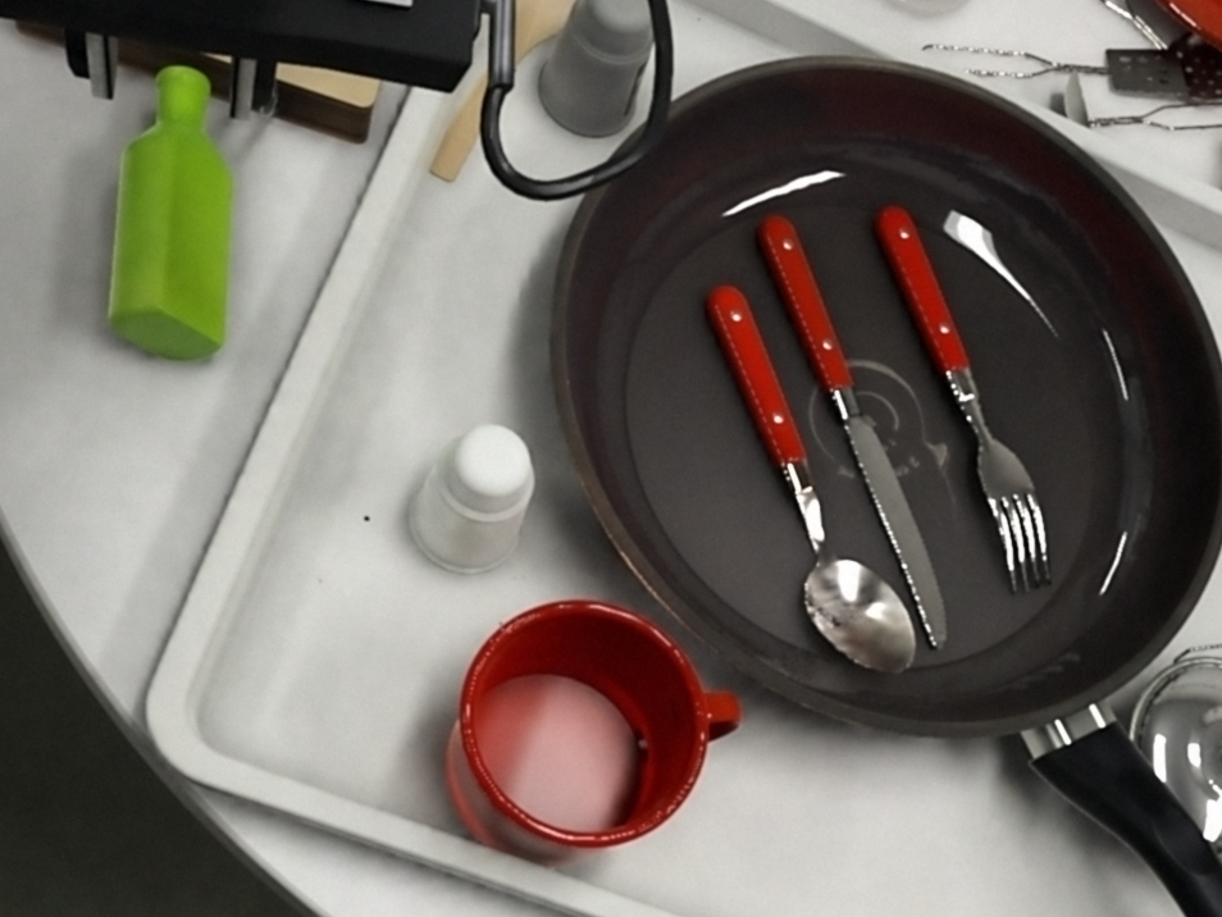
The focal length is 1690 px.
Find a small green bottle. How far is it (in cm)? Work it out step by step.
Location: (185, 308)
Edge pixels: (165, 359), (180, 66)
Span in the image = sqrt((180 - 165)^2 + (359 - 66)^2) = 293 px
Actual span: about 12.2 cm
Depth = focal length * actual span / span in the image = 1690 * 12.2 / 293 = 70.4 cm
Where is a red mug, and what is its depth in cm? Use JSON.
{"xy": [594, 724], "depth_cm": 68.7}
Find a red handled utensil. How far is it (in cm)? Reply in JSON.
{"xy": [852, 614], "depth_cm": 73.0}
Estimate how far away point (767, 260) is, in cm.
77.2
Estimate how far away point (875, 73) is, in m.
0.756
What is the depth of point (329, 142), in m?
0.733
